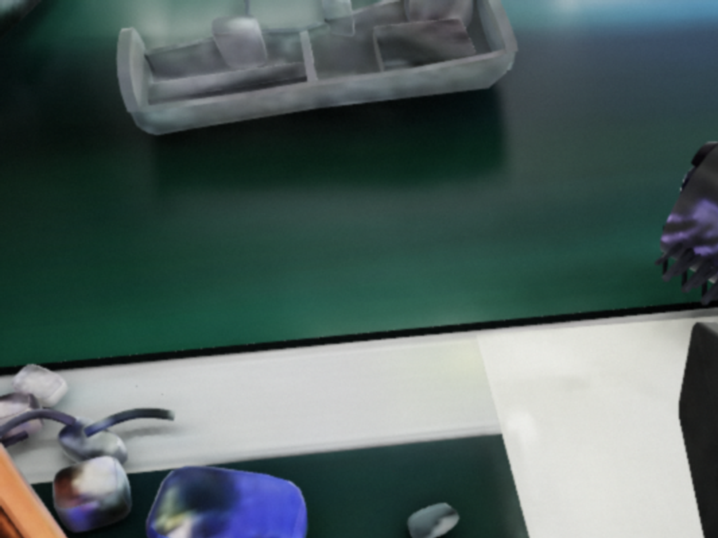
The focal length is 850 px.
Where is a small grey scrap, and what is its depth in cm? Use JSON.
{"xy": [425, 525], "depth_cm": 29.3}
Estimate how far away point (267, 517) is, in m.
0.272
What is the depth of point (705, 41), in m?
0.581
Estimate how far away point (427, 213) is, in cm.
46.3
